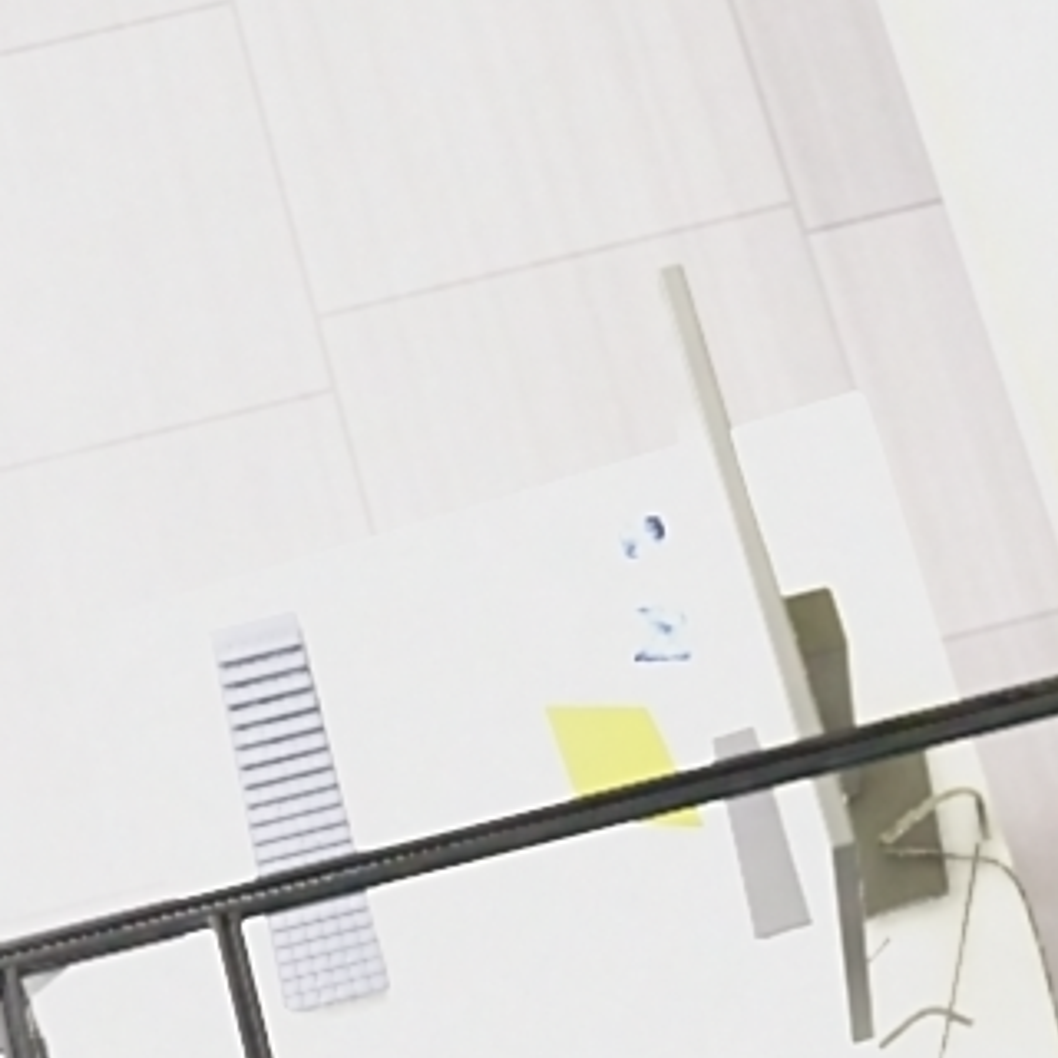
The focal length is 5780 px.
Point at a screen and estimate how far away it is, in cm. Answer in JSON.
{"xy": [808, 666], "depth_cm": 453.9}
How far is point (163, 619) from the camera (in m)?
4.842
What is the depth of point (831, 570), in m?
4.862
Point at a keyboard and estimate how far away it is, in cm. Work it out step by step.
Position in the image: (276, 702)
Edge pixels: (228, 752), (326, 729)
Size in the image = √((326 − 228)² + (752 − 729)²) = 101 px
True size ≈ 8.2 cm
Distance from the camera = focal length × true size ÷ size in the image = 5780 × 8.2 ÷ 101 = 469.3 cm
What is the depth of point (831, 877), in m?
4.338
